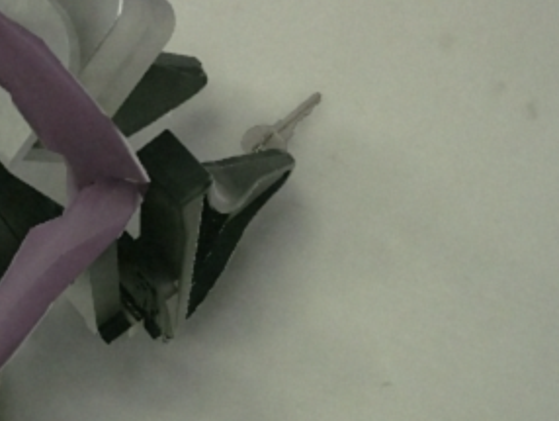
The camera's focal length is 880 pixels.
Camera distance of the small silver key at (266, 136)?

0.354m

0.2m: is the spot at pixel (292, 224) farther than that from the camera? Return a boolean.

true

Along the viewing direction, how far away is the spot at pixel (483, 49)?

0.393m

